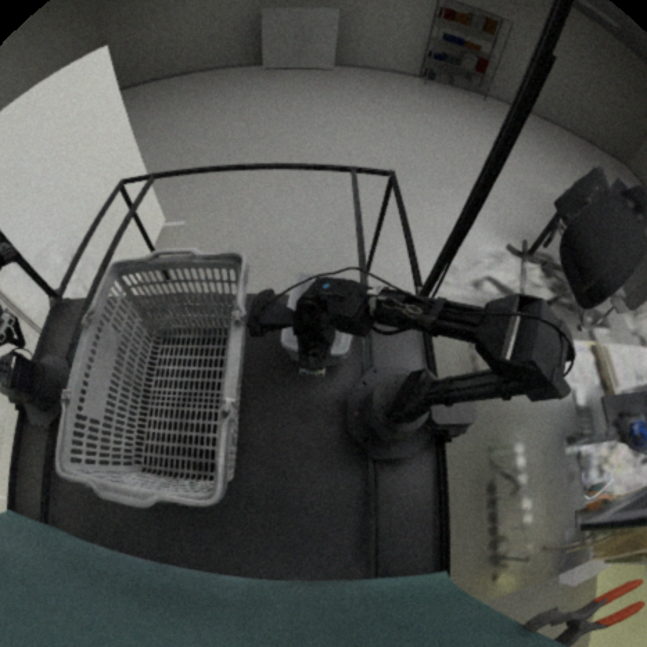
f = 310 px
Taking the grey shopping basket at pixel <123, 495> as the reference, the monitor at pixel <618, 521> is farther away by 0.082 metres.
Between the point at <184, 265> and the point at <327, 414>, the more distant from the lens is the point at <327, 414>.
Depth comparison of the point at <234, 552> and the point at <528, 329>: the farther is the point at <234, 552>.
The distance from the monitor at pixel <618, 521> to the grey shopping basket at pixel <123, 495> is 1.111 metres.
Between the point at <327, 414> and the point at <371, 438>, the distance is 0.117 metres.
